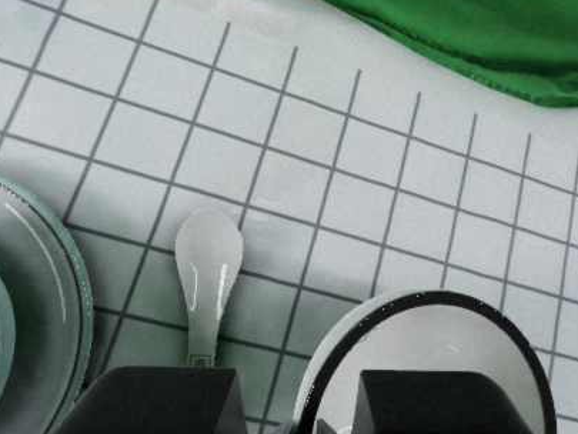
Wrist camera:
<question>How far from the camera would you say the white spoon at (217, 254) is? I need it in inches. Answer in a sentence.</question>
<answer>I'd say 7.8 inches.</answer>
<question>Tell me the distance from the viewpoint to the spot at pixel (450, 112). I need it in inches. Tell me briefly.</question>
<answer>Somewhere near 8.6 inches.</answer>
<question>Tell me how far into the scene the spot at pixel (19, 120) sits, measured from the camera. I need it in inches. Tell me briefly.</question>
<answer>Depth: 7.6 inches.</answer>
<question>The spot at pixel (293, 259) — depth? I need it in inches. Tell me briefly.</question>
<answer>Around 8.1 inches.</answer>
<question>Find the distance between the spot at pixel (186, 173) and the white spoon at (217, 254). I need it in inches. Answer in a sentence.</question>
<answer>It's about 2.1 inches.</answer>
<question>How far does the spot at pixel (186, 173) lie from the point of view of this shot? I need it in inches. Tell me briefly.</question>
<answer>Somewhere near 7.9 inches.</answer>
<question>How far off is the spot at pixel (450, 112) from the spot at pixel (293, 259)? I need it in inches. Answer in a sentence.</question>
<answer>The distance is about 6.2 inches.</answer>
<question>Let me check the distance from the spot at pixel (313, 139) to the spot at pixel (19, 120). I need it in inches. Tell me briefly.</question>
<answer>About 6.8 inches.</answer>
